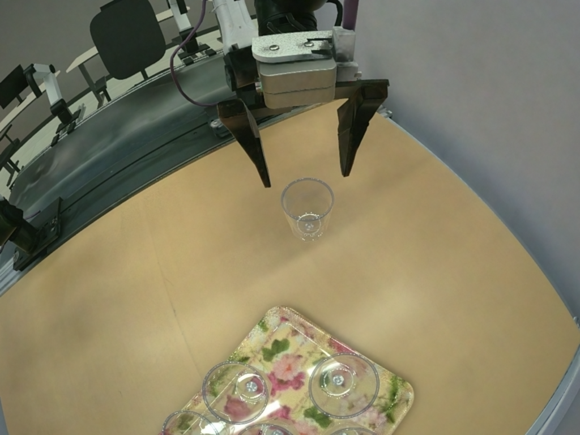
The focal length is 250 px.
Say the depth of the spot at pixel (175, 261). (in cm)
35.2 centimetres
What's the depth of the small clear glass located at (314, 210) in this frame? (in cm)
36.1 centimetres
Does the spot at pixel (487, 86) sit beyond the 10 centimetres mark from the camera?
Yep
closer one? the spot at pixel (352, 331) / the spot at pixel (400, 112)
The spot at pixel (352, 331)
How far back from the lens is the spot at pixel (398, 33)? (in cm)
38.6 centimetres
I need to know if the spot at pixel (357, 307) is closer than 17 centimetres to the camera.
Nope
